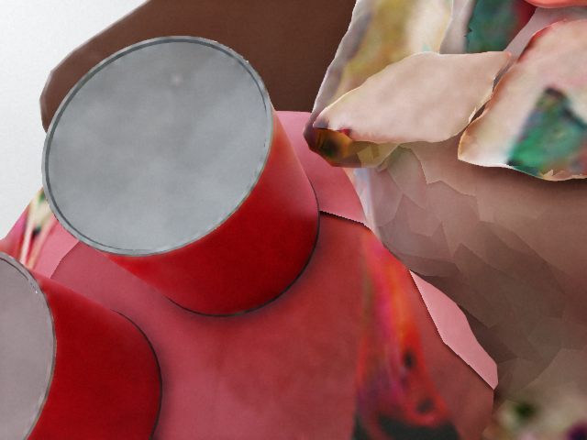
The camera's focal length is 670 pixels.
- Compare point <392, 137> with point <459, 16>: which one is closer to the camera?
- point <392, 137>
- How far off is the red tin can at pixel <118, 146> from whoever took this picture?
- ~18.6 cm
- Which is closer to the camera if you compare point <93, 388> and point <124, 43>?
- point <93, 388>
